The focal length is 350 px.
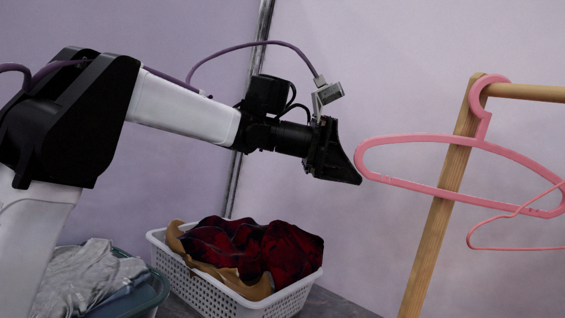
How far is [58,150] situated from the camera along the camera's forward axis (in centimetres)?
28.5

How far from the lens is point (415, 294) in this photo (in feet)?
2.227

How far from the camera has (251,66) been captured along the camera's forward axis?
1.029 m

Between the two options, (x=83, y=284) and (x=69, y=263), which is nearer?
(x=83, y=284)

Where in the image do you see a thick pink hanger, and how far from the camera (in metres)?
[483,114], 0.602 metres

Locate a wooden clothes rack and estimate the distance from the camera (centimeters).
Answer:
(444, 207), 65.1 centimeters

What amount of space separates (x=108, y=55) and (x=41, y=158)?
4.13 inches

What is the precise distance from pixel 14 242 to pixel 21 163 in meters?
0.070

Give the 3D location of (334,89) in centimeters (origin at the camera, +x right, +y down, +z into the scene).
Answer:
(8.3, -11.1, 55.4)

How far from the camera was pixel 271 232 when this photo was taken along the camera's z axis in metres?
0.719

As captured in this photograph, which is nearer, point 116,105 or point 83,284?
point 116,105

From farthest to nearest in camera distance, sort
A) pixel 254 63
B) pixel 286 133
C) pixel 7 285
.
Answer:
pixel 254 63 > pixel 286 133 > pixel 7 285

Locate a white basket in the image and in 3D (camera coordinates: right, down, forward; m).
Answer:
(247, 307), at (-0.062, 0.264, 0.619)

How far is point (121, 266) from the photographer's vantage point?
0.643 meters

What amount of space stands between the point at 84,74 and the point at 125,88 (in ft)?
0.112

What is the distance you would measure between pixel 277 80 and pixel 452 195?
37.4 centimetres

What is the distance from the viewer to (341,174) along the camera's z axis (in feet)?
1.931

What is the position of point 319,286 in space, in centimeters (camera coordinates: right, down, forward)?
(9.9, 34.6, 94.1)

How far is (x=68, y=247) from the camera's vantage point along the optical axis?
2.216ft

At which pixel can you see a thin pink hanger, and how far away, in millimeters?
[506, 216], 429 millimeters

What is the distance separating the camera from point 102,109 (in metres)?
0.307
